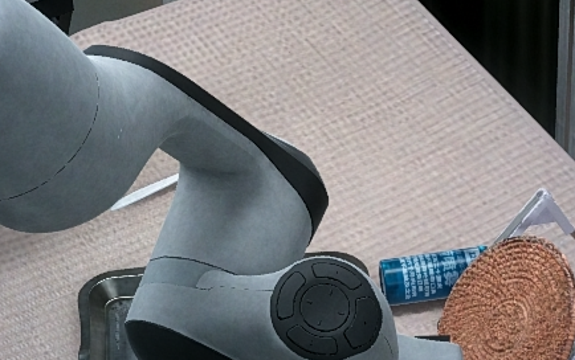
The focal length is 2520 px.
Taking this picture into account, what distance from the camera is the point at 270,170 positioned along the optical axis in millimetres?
1655

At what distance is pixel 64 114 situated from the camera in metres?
1.42

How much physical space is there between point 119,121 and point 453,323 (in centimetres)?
71.4

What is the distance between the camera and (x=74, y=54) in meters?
1.44

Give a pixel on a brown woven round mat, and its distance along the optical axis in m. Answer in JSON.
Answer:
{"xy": [514, 352], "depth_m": 2.060}

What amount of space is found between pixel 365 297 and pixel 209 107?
155 mm

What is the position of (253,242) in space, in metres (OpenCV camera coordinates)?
(-0.022, 0.041, 1.644)

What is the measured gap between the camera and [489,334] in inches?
82.27

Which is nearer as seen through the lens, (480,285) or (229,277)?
(229,277)

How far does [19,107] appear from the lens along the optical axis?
139.5 cm

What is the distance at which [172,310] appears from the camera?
1624 mm

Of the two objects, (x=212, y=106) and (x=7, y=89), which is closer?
(x=7, y=89)

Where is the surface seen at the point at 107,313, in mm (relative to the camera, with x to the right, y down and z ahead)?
(-157, 116, 2200)

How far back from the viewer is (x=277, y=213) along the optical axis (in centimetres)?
165.6

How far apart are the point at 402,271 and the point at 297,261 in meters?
0.50

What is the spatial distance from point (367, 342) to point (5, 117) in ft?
1.03

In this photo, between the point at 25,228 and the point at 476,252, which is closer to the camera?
the point at 25,228

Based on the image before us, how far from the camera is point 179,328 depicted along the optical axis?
5.318 feet
